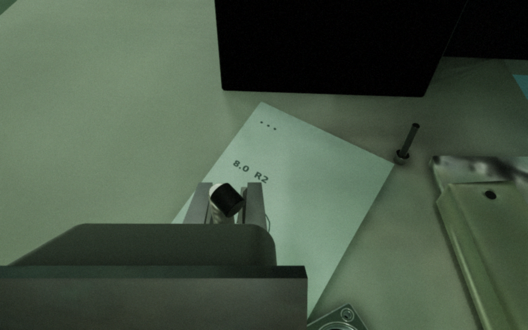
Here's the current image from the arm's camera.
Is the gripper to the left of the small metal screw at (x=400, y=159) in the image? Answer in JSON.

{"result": true}

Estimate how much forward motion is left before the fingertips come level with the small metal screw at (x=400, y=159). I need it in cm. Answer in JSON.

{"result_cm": 16.3}

